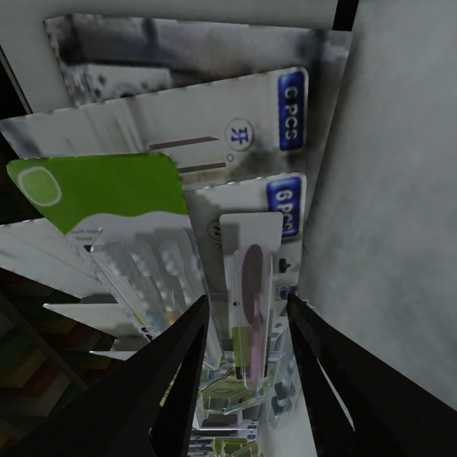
For the tool tip to get to point 244,18, move it 0 inches left, 7 inches up and 4 inches forward.
In the wrist camera image, the vertical offset of point 358,97 from the gripper's pointing line is 5 inches up.
Depth aside, aligning with point 363,174 needs a move of 3 inches right and 3 inches up.
The axial distance from the jaws to point 358,97 is 3 inches.
The camera sees point 363,174 at a depth of 5 inches.
The off-center distance of point 358,97 from the gripper centerline is 3 inches right.
